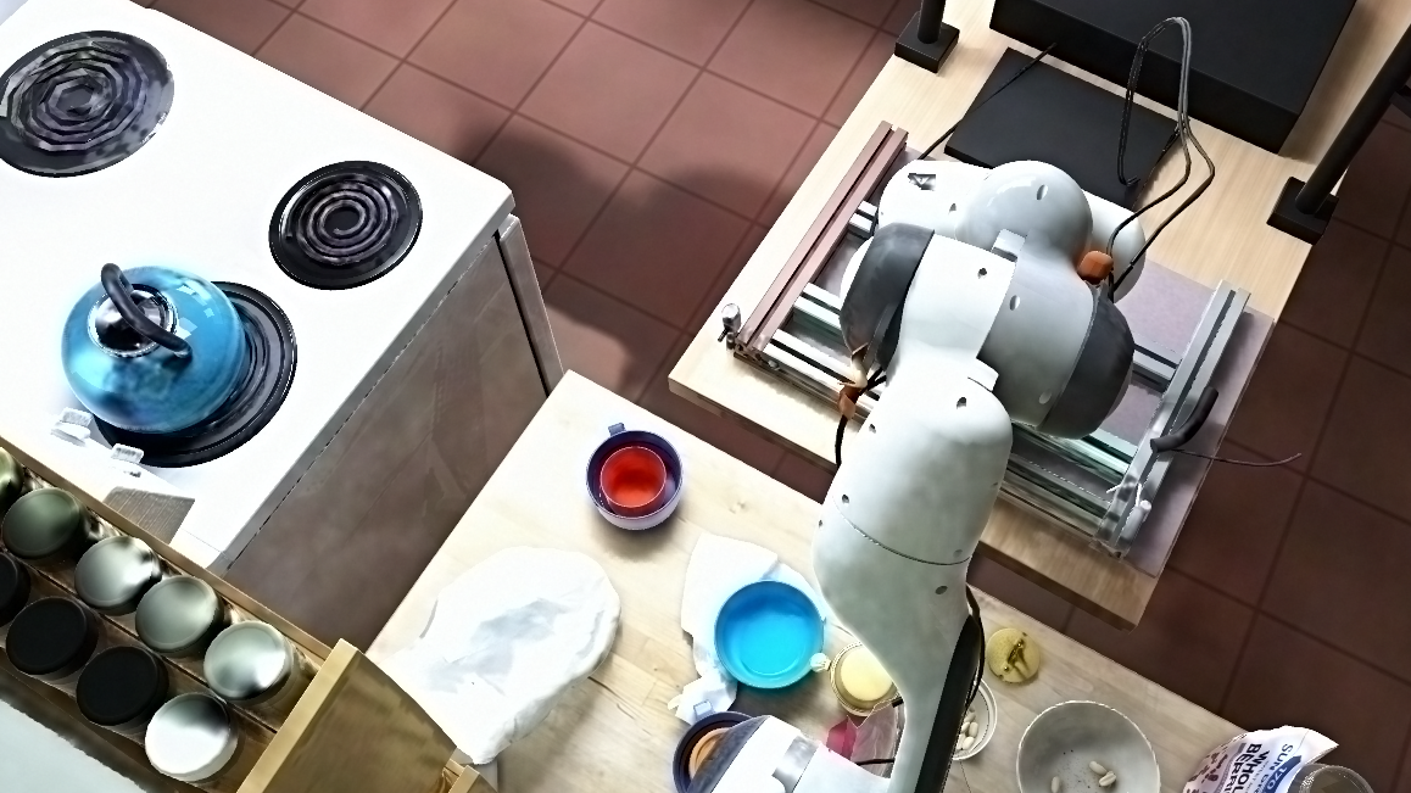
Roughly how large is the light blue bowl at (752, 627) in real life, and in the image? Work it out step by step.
True size: about 11.6 cm
Edge pixels: (729, 595), (807, 673)
Apparent size = sqrt((807 - 729)^2 + (673 - 595)^2) = 110 px
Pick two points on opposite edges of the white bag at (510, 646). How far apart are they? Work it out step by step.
True size: about 16.1 cm
Edge pixels: (448, 583), (560, 698)
Apparent size = sqrt((560 - 448)^2 + (698 - 583)^2) = 161 px
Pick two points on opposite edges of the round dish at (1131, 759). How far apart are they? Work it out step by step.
True size: about 14.2 cm
Edge pixels: (1016, 775), (1159, 775)
Apparent size = 1159 - 1016 = 143 px
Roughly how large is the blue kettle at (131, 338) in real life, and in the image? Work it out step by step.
True size: about 19.3 cm
Edge pixels: (71, 308), (233, 389)
Apparent size = sqrt((233 - 71)^2 + (389 - 308)^2) = 181 px
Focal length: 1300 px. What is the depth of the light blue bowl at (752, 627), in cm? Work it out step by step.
Distance = focal length * true size / apparent size = 1300 * 11.6 / 110 = 137.1 cm
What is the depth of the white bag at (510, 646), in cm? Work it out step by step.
Distance = focal length * true size / apparent size = 1300 * 16.1 / 161 = 130.0 cm
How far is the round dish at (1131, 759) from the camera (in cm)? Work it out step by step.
Distance = focal length * true size / apparent size = 1300 * 14.2 / 143 = 129.1 cm
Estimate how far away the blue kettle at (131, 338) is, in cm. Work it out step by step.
Distance = focal length * true size / apparent size = 1300 * 19.3 / 181 = 138.6 cm
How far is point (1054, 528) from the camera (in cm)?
152.0
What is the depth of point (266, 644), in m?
0.652
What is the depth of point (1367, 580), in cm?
237.8
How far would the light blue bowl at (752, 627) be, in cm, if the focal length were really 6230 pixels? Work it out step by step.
Distance = focal length * true size / apparent size = 6230 * 11.6 / 110 = 657.0 cm
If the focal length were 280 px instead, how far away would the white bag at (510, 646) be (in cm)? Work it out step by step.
Distance = focal length * true size / apparent size = 280 * 16.1 / 161 = 28.0 cm
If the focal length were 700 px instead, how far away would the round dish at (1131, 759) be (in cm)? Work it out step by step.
Distance = focal length * true size / apparent size = 700 * 14.2 / 143 = 69.5 cm
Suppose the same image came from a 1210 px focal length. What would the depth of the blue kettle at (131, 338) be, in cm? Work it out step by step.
Distance = focal length * true size / apparent size = 1210 * 19.3 / 181 = 129.0 cm
